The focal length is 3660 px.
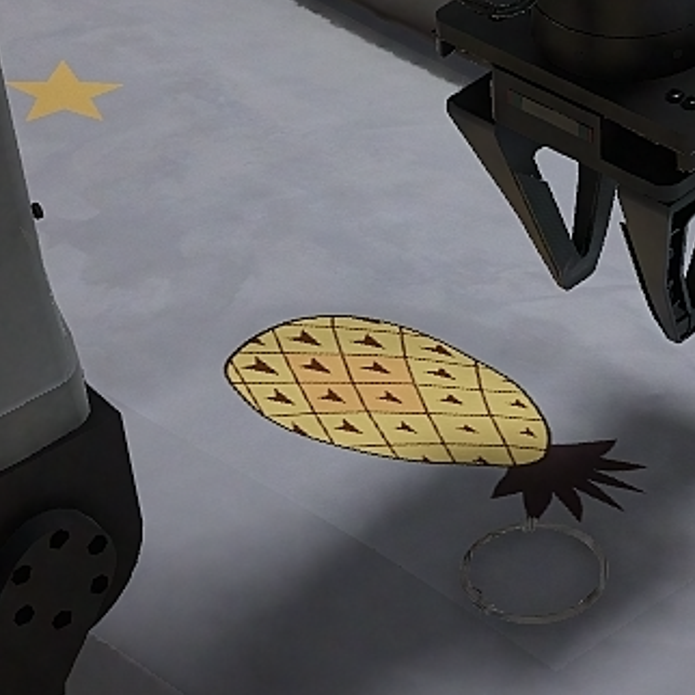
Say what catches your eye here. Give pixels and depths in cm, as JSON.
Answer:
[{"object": "thin metal bangle", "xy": [590, 542], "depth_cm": 115.8}]

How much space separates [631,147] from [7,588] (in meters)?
0.230

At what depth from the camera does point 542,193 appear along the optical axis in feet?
3.657

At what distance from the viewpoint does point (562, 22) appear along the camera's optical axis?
1.053 meters

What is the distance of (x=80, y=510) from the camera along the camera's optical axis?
989 mm

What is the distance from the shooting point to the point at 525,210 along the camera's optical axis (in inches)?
44.03

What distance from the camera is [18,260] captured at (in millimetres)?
949

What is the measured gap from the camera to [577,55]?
105.5 centimetres

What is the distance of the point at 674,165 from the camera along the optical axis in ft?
3.466

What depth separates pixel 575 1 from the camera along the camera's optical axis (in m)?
1.045

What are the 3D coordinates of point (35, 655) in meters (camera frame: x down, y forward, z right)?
(0.083, 0.993, -0.084)

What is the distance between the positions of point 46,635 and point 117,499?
0.041 meters

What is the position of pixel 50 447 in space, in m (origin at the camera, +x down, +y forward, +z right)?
(0.027, 0.973, -0.078)
